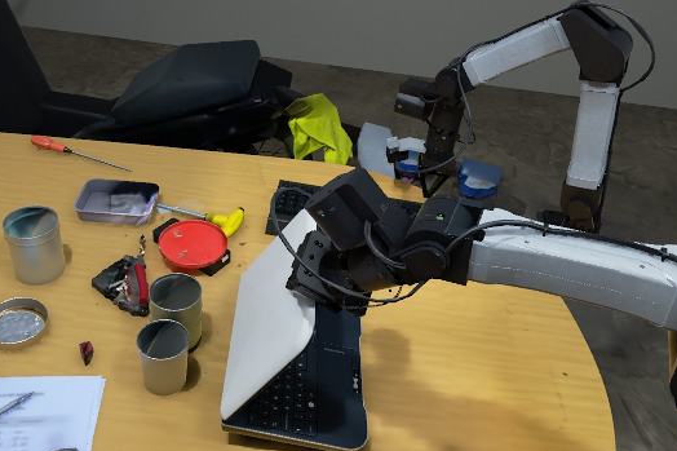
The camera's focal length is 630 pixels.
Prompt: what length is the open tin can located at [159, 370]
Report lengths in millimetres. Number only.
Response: 105

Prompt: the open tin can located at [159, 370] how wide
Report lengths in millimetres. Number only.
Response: 63

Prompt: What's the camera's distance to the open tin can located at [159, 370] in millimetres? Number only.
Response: 848

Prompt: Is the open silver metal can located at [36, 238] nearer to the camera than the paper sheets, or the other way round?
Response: paper sheets

